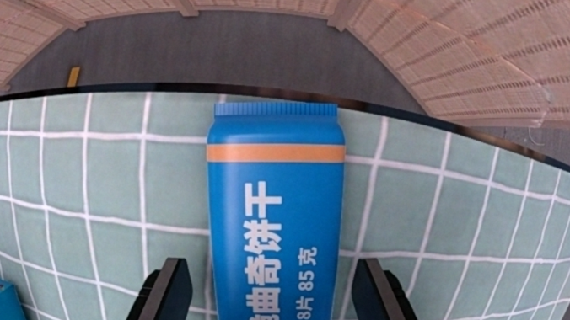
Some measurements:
Check whether the spot at pixel [43, 269] sits less than 72mm away from the jaw tips.
=> no
How far is the spot at pixel [41, 307] from where the fingertips are? Report lengths in mm.
=> approx 200mm
Which side would I find the spot at pixel [319, 136] on relative to my fingers, left or right?
=> Hmm, right.
How much up or down, in tool terms, separates the jaws' aim from the spot at pixel [319, 136]? Report lengths in mm.
=> Offset is 54mm up.
How much more forward travel do the fingers need to be level with the spot at pixel [319, 136]? Report lengths in mm.
=> 12mm forward.
